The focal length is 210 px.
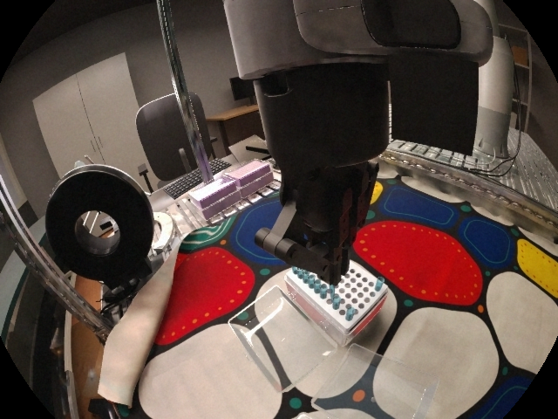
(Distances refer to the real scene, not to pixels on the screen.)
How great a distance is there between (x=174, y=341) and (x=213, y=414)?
0.131 metres

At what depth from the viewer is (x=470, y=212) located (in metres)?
0.355

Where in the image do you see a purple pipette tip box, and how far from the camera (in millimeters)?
(262,174), 591 millimeters

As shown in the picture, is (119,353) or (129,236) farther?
(129,236)

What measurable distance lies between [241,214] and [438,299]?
45.4cm

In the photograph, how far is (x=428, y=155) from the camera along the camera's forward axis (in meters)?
0.468

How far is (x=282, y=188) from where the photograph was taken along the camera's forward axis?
11.3cm

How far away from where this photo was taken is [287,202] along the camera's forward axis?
117 millimetres

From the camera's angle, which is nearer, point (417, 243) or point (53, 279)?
point (53, 279)

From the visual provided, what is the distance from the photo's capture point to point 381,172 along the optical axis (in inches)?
22.25

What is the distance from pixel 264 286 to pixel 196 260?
0.543 ft

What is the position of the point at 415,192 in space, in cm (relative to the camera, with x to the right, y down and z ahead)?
(35.0, -4.4, 46.3)

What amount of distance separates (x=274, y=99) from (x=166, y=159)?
138.6 centimetres

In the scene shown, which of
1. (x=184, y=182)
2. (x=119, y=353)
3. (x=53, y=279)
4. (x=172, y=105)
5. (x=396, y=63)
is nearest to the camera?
(x=396, y=63)

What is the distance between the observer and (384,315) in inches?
9.66

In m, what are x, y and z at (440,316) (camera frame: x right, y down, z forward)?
(0.233, 0.154, 0.213)

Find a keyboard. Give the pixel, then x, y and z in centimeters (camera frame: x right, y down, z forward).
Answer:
(196,179), at (-31.7, -11.6, 76.5)

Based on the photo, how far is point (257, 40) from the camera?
6.6cm

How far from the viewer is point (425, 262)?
29.7 cm
